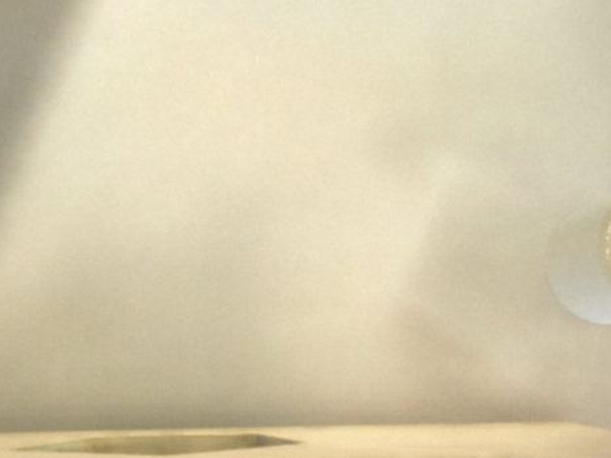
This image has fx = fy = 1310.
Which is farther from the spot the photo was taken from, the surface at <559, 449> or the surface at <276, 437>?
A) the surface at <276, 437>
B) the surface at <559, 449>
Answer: A
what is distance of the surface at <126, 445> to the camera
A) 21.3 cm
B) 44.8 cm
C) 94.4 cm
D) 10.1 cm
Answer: A
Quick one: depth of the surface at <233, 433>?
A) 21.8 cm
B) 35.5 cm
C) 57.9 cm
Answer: A
